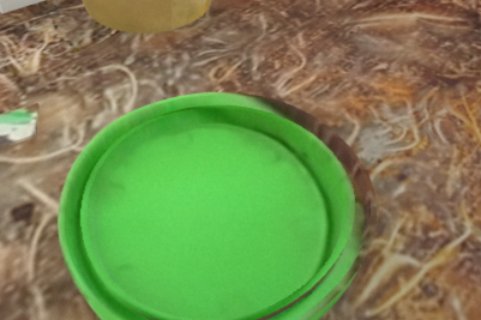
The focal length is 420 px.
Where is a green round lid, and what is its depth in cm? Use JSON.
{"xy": [257, 224], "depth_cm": 11.0}
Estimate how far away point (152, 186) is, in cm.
11.8
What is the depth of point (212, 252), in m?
0.105
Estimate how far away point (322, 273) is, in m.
0.094
